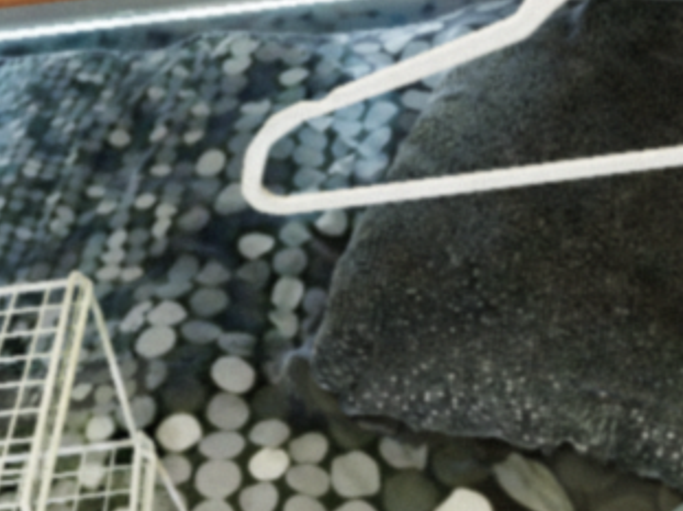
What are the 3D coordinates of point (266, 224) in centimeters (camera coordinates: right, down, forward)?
(-9.2, -3.8, 139.0)

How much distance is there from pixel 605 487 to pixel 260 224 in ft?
1.735

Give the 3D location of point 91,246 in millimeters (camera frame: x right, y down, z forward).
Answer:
(-322, -10, 1439)

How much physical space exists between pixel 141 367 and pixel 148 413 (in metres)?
0.058

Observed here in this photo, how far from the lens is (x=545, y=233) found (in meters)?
1.107

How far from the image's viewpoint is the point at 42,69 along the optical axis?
1.757 metres

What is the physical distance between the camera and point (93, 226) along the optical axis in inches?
57.82

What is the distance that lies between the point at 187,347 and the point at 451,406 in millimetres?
325

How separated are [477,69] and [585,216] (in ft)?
0.959

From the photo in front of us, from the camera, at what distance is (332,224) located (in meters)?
1.374

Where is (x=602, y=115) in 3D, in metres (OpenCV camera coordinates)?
(0.271, -0.148, 1.210)

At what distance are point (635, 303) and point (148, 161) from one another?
2.462 ft

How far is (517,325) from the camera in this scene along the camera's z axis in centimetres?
106.1

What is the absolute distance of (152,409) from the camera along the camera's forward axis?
120.0 cm

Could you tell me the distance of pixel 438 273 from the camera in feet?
3.652

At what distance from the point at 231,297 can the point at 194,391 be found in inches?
5.52

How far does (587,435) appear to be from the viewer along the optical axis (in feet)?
3.364

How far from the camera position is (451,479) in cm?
107.2
